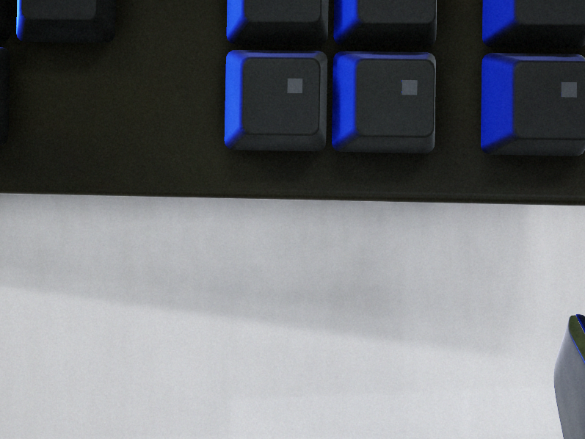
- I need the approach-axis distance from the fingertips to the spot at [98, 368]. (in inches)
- 1.4 inches.
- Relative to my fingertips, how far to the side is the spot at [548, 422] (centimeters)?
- Right by 6.5 centimeters.
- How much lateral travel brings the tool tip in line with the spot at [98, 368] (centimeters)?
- Left by 3.0 centimeters.
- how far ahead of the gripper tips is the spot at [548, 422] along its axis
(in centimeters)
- 3.3 centimeters.
